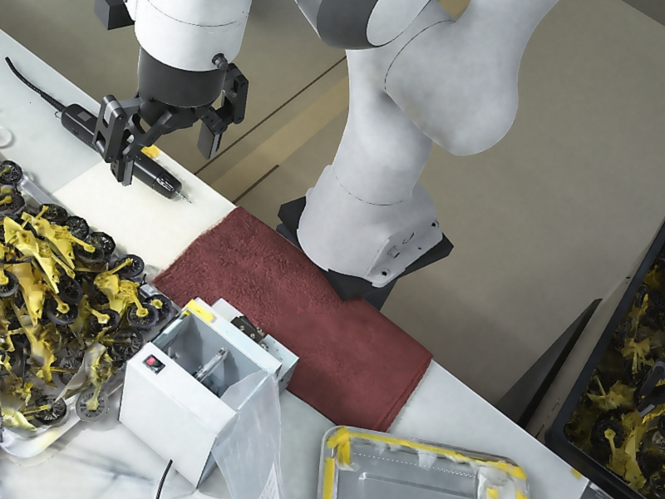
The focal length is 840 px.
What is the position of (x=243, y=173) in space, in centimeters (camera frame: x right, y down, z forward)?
(-23.9, -20.5, 226.9)

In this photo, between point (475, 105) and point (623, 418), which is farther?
point (623, 418)

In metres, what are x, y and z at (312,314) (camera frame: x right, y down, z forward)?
(-0.027, 0.088, 1.142)

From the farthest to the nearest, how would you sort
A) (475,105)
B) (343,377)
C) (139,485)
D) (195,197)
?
(195,197) → (343,377) → (139,485) → (475,105)

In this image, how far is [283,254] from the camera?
1.190 m

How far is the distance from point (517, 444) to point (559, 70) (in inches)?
82.41

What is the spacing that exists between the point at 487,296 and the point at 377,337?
1.142m

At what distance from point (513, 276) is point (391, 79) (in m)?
1.453

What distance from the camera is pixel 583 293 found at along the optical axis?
7.659ft

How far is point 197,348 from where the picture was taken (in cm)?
95.7

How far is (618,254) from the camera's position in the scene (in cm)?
246.1

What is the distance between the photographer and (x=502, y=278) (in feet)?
7.509

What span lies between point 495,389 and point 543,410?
2.188ft

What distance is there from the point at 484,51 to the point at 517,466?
0.512m

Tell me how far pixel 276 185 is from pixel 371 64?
1.335 m

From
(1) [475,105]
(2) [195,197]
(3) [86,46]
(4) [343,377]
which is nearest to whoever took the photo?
(1) [475,105]

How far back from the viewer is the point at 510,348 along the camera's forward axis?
215.3cm

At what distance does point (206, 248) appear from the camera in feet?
3.810

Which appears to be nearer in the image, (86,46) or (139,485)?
(139,485)

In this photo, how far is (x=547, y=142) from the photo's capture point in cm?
268.3

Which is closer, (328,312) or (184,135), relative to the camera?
(328,312)

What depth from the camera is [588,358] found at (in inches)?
47.56

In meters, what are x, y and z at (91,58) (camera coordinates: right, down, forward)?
(-0.685, -0.543, 2.380)
